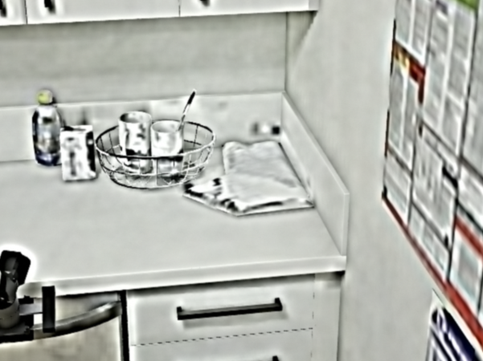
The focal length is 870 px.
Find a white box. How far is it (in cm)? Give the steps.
Pixel: (74, 148)
Edge pixels: (76, 125), (79, 179)
Apparent size = sqrt((79 - 76)**2 + (179 - 125)**2) = 54 px
Physical size ~ 14.3 cm
Distance = focal length * physical size / apparent size = 870 * 14.3 / 54 = 230.4 cm
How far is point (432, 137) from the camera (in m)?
1.385
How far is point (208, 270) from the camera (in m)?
1.901
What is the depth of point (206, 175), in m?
2.317
